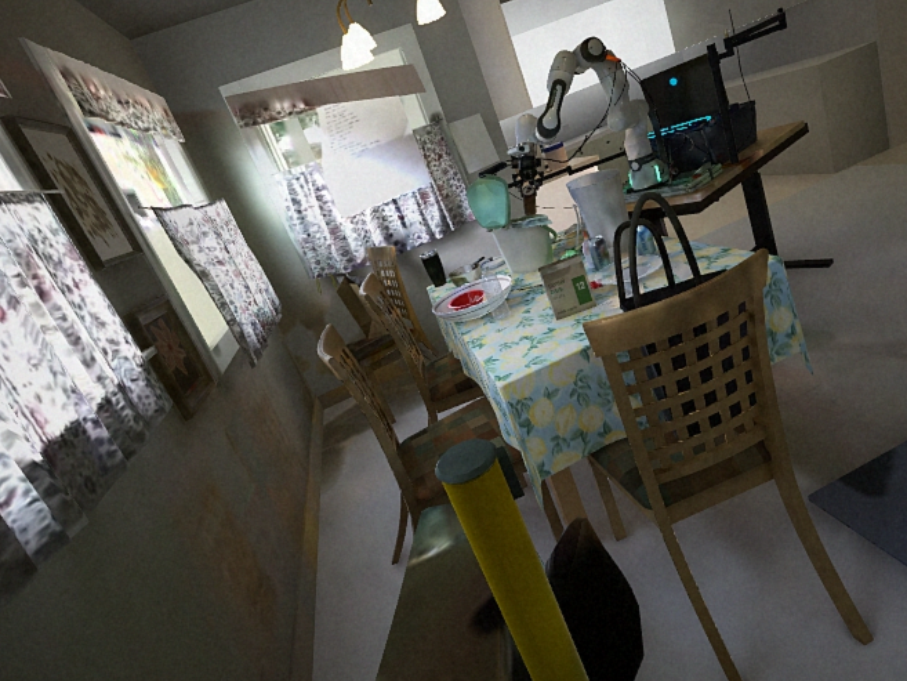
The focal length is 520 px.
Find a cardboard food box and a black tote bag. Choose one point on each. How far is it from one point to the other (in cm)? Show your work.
Cardboard food box: pixel (572, 294), depth ≈ 163.8 cm
Black tote bag: pixel (673, 290), depth ≈ 138.0 cm
Offset across the image ≈ 21.7 cm
Depth offset = 163.8 - 138.0 = 25.8 cm
Distance = sqrt(offset across the image^2 + depth offset^2) = sqrt(21.7^2 + 25.8^2) = 33.7 cm
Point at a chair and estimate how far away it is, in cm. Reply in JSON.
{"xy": [706, 474], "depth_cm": 128.8}
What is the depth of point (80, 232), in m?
1.464
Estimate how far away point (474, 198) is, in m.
2.222
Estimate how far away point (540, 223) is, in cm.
216.6
